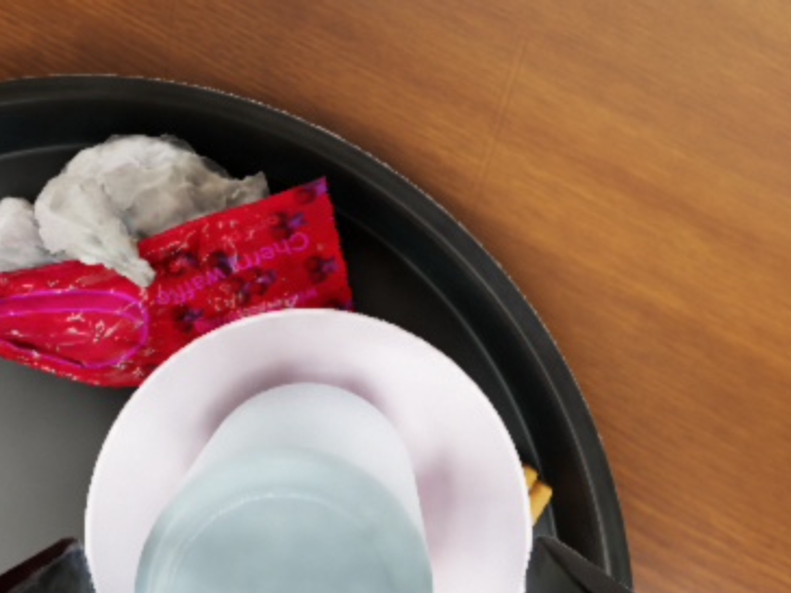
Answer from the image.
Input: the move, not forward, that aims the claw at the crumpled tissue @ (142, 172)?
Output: left: 58 mm and up: 66 mm
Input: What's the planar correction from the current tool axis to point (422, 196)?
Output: right: 34 mm and up: 59 mm
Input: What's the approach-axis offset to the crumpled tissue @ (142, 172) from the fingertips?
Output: 100 mm
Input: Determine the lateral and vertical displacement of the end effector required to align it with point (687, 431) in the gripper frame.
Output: right: 137 mm and down: 25 mm
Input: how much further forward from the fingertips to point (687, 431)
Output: 89 mm
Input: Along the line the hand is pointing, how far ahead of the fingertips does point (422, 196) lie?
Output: 99 mm
